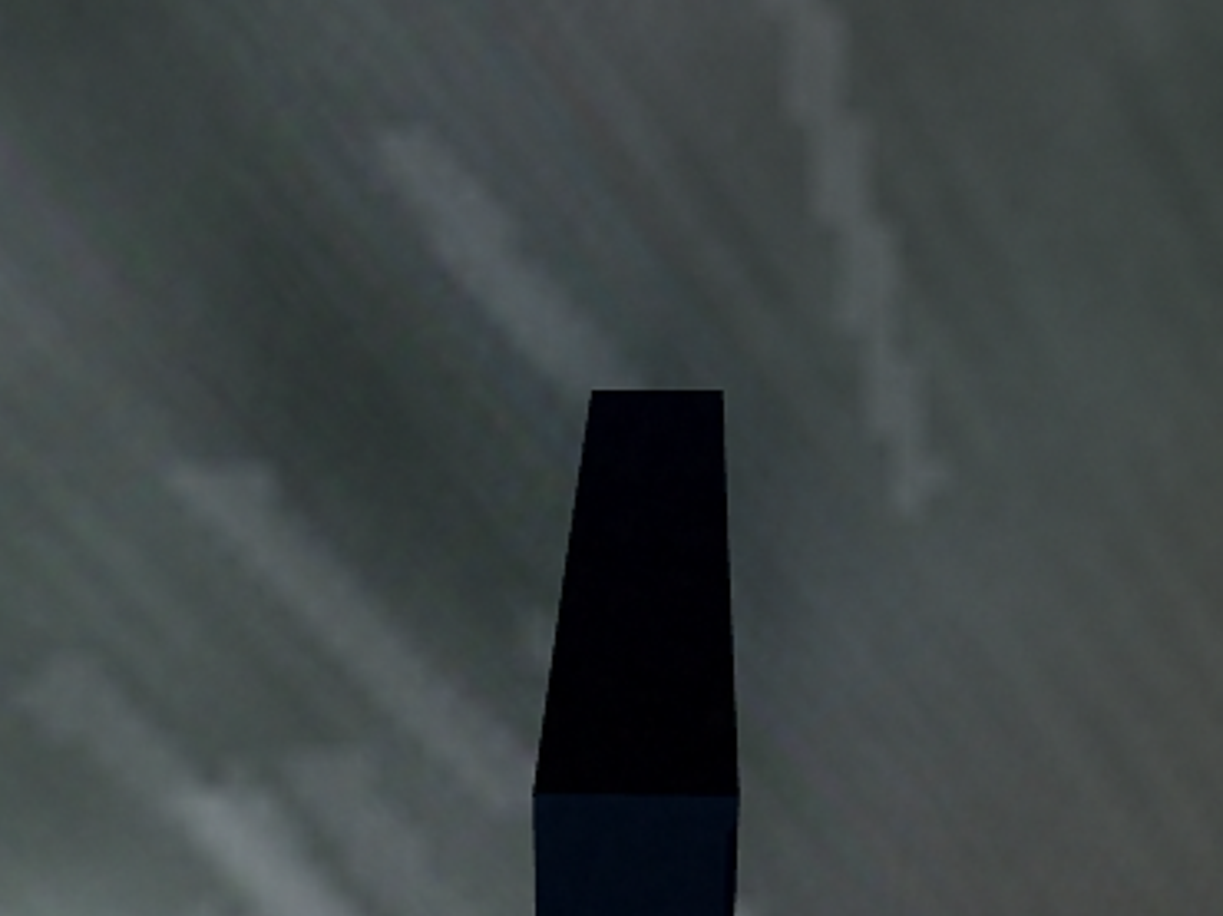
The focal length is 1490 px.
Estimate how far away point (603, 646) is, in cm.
8.8
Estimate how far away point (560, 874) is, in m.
0.08
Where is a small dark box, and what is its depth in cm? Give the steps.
Pixel: (619, 768)
Endpoints: (542, 735), (737, 735)
Size in the image = 737 - 542 = 195 px
True size ~ 1.1 cm
Depth = focal length * true size / size in the image = 1490 * 1.1 / 195 = 8.4 cm
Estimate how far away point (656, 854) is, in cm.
7.7
